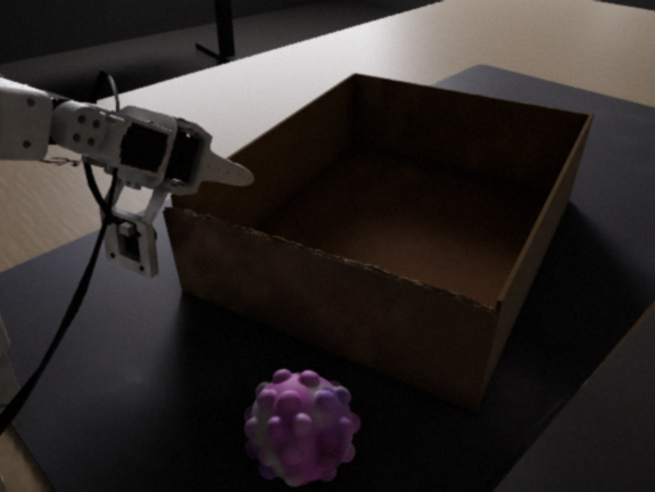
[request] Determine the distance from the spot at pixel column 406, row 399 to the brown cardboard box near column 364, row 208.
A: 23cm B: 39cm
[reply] A
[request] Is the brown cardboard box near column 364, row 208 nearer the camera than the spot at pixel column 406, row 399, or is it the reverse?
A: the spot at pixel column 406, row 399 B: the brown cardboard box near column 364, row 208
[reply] A
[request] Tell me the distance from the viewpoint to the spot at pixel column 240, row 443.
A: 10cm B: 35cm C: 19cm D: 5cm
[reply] B
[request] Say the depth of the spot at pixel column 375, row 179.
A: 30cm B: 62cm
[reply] B
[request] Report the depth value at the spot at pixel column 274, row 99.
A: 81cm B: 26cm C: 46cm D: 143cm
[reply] A
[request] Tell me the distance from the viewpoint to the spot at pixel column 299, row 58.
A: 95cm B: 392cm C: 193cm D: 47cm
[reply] A
